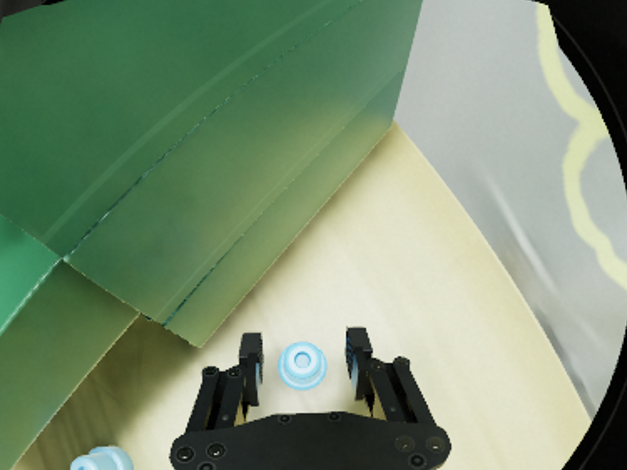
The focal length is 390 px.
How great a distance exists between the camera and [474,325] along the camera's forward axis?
0.224 metres

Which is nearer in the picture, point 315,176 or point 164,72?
point 164,72

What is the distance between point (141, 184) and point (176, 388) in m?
0.153

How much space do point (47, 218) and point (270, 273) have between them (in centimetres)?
17.0

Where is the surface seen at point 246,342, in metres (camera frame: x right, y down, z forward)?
(-0.029, 0.046, 0.162)

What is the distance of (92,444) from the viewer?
18.4cm

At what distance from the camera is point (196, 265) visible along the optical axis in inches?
5.83

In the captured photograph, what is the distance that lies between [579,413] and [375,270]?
0.568 feet

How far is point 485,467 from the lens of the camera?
0.608 feet

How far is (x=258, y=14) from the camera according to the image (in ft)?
0.303

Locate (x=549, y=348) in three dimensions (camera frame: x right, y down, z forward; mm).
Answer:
(156, 73, 217)

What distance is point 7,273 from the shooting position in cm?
14.4

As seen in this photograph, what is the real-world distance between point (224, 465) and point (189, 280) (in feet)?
0.248

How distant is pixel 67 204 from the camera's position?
76mm

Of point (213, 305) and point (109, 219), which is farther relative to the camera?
point (213, 305)

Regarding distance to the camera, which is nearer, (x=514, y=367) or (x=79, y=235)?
(x=79, y=235)

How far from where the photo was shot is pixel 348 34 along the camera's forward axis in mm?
140
